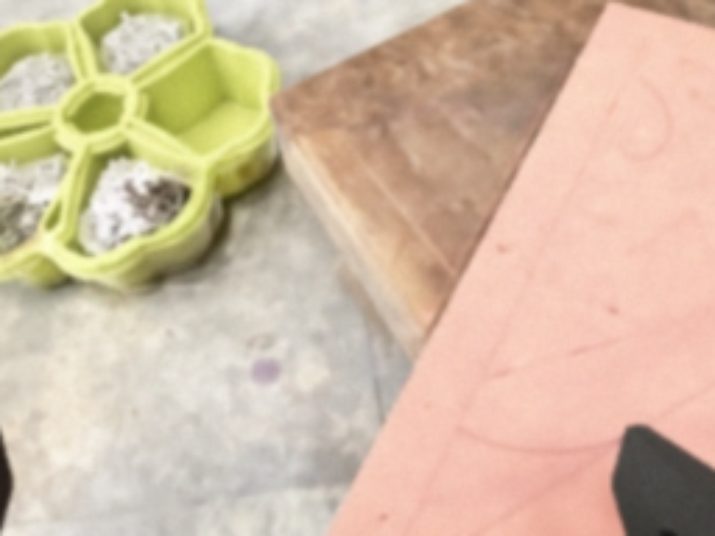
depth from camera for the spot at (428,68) ~0.31 metres.
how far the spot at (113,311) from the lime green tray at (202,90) ~0.16 metres.
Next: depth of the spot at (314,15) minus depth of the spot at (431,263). ~0.23 metres.
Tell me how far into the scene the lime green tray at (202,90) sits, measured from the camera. ~0.45 metres.
